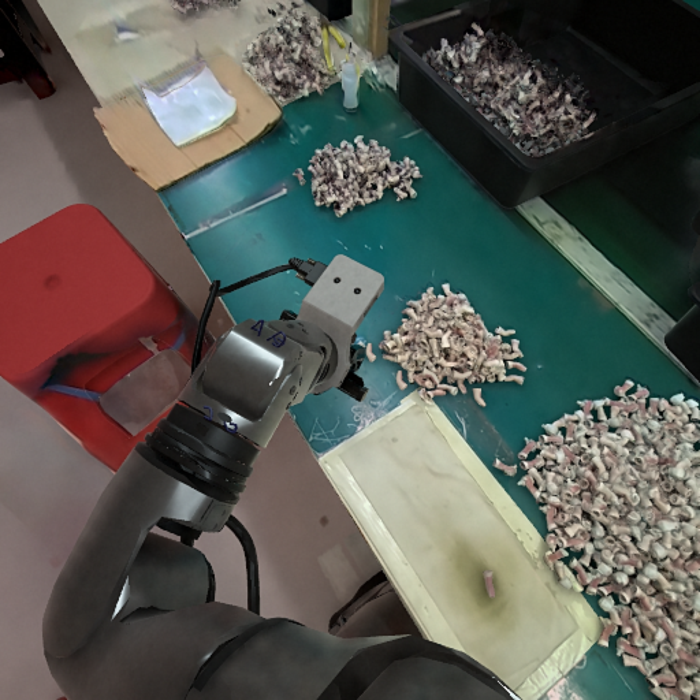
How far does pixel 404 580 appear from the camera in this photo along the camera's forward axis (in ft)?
1.408

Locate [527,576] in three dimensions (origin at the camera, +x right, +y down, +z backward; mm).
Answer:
(164, 210, -429)

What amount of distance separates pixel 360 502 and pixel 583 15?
0.871 m

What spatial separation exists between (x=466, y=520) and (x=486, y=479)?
1.81 inches

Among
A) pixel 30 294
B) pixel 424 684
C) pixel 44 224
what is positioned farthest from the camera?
pixel 44 224

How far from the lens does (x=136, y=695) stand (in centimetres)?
16.3

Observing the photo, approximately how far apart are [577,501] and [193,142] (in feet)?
2.188

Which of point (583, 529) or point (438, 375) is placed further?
point (438, 375)

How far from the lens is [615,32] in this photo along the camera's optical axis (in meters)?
0.750

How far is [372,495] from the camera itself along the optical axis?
461 mm

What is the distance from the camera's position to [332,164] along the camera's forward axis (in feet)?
2.030

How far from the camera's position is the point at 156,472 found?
0.238 metres

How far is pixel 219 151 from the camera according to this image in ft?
2.171

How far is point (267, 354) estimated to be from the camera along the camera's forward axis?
26.5 centimetres

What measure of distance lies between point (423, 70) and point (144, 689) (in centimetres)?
67.3

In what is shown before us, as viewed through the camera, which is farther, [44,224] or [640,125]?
[44,224]

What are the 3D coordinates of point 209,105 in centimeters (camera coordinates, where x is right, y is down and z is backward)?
(-21.1, -36.7, -69.6)
